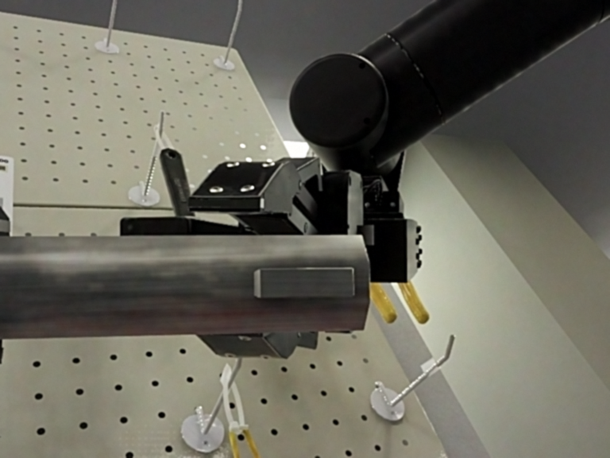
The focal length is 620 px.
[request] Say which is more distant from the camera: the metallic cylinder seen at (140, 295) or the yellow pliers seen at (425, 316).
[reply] The yellow pliers
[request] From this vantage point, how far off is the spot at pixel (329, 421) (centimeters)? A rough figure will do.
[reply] 53 centimetres
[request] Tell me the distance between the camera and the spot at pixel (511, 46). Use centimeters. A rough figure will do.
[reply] 40 centimetres
